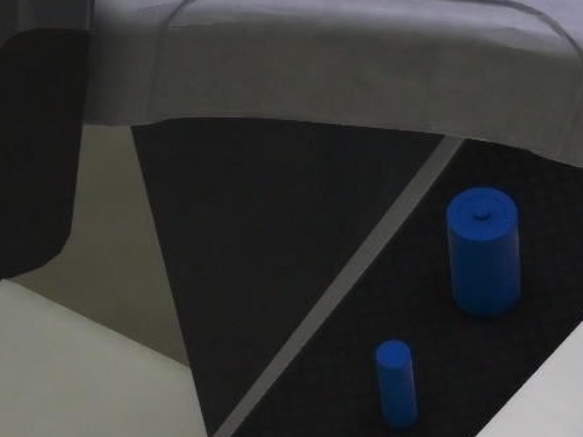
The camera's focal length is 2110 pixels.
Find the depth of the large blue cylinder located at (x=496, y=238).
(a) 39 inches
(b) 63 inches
(a)
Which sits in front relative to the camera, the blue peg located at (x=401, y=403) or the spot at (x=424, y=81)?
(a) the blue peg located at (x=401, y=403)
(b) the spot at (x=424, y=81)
(b)
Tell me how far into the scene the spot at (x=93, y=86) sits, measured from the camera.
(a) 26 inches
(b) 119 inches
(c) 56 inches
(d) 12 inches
(a)
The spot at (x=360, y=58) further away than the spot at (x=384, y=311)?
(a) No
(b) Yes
(a)
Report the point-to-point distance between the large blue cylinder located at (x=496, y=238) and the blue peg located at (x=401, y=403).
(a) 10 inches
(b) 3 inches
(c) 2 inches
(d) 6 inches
(b)
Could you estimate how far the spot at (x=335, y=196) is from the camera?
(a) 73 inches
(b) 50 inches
(b)
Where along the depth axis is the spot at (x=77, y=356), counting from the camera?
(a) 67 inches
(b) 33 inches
(a)
